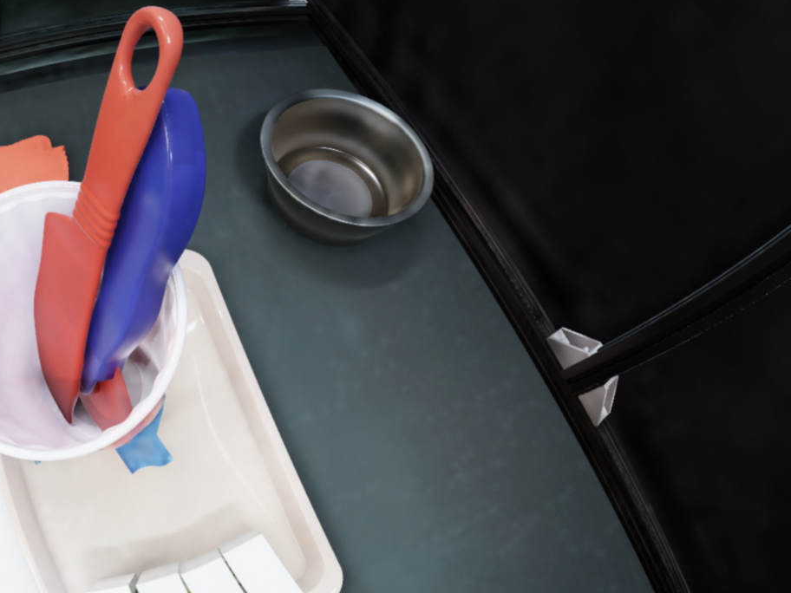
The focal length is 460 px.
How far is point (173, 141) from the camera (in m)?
0.117
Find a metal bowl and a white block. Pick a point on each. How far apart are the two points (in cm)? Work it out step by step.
Metal bowl: pixel (319, 161), depth ≈ 35.2 cm
White block: pixel (155, 586), depth ≈ 14.0 cm
Difference in the image plane ≈ 21.2 cm
Depth difference = 35.2 − 14.0 = 21.2 cm
Total distance = √(difference in the image plane² + depth difference²) = √(21.2² + 21.2²) = 30.0 cm
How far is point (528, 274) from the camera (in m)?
0.337
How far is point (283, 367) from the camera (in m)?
0.256
